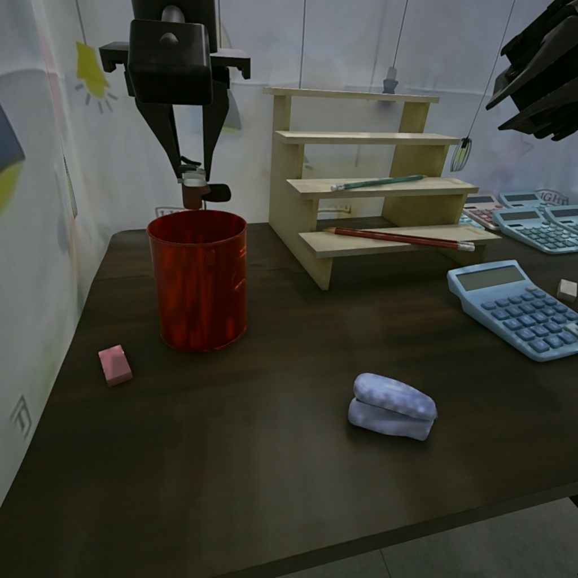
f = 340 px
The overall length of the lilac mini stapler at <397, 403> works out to 6.5 centimeters.
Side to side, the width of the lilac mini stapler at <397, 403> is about 4.6 centimeters.
